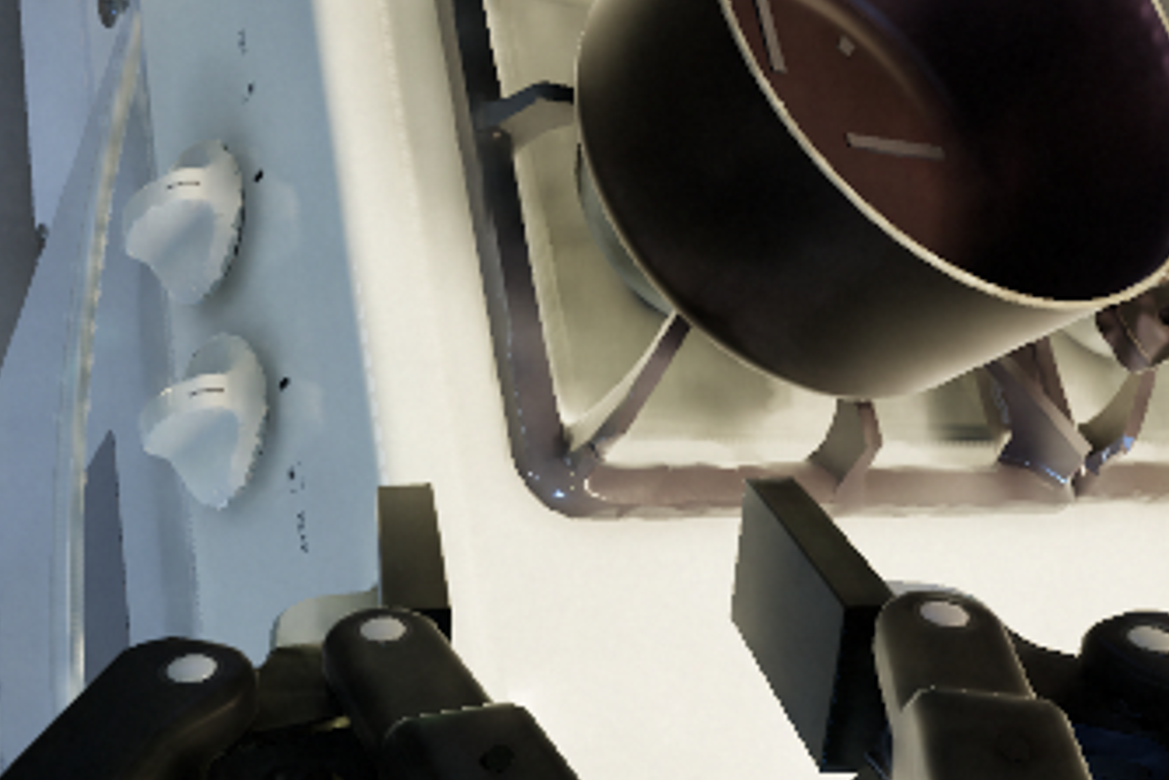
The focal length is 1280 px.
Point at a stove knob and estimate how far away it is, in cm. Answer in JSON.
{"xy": [194, 225], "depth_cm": 43.2}
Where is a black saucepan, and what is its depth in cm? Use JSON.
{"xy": [754, 253], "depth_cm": 35.6}
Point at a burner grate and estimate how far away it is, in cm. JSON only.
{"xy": [859, 487], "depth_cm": 42.7}
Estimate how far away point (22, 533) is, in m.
0.828
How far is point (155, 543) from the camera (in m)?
0.533
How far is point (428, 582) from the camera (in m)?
0.140
